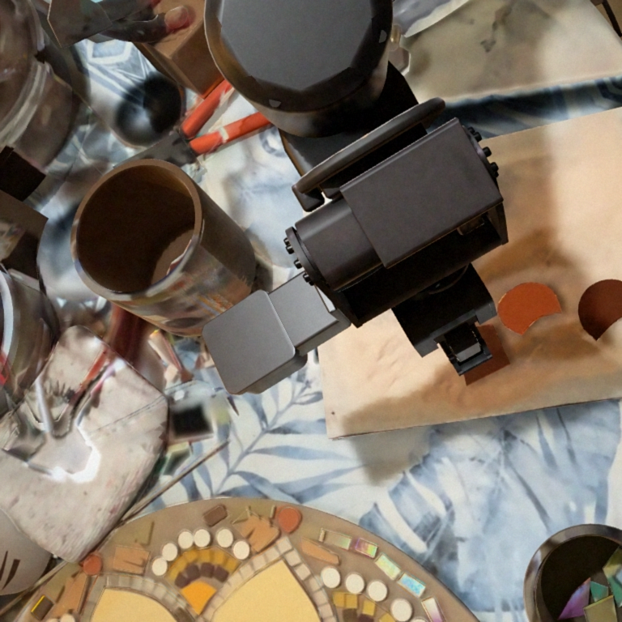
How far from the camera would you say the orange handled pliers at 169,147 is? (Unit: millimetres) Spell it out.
Six hundred eighty-six millimetres.
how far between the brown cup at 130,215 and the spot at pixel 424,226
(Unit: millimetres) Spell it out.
Three hundred sixty-one millimetres.
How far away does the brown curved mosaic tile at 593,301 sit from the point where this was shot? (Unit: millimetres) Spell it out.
Five hundred forty-nine millimetres.
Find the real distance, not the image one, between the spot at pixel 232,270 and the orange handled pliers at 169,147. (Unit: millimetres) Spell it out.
One hundred sixty millimetres.
